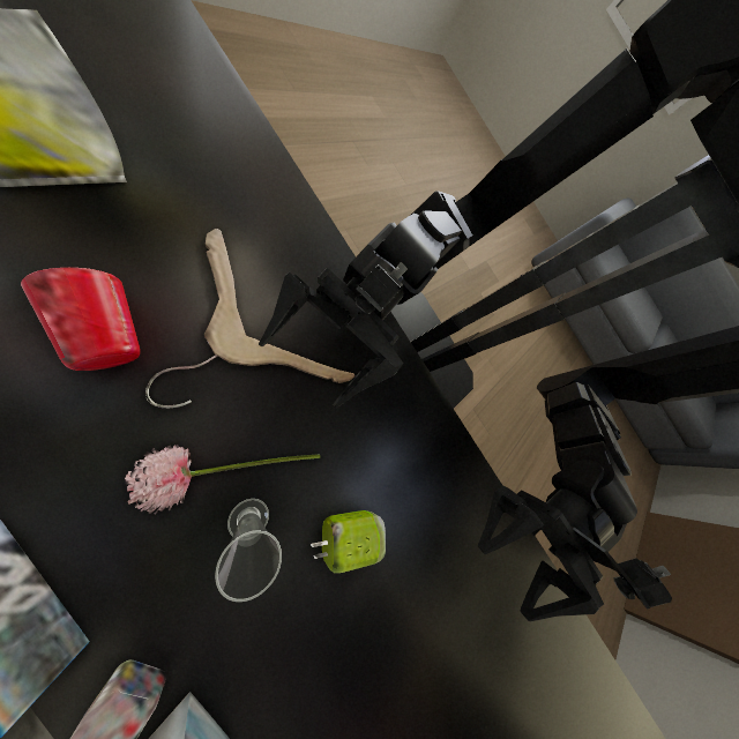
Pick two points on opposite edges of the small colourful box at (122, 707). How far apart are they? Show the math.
True size ≈ 4.8 cm
Edge pixels: (99, 693), (146, 722)
Apparent size = sqrt((146 - 99)^2 + (722 - 693)^2) = 55 px
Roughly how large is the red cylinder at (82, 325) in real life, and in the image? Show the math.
True size ≈ 10.5 cm
Edge pixels: (67, 267), (94, 369)
Apparent size = sqrt((94 - 67)^2 + (369 - 267)^2) = 106 px
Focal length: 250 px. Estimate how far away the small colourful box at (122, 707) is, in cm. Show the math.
Distance from the camera = focal length * true size / apparent size = 250 * 4.8 / 55 = 21.8 cm
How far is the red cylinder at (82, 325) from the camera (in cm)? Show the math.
Distance from the camera = focal length * true size / apparent size = 250 * 10.5 / 106 = 24.8 cm
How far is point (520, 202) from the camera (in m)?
0.428
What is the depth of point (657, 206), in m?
0.415
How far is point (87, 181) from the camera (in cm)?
33.6
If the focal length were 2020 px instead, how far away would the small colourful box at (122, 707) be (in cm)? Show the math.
Distance from the camera = focal length * true size / apparent size = 2020 * 4.8 / 55 = 176.3 cm
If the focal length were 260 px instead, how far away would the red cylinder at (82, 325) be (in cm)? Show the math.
Distance from the camera = focal length * true size / apparent size = 260 * 10.5 / 106 = 25.8 cm
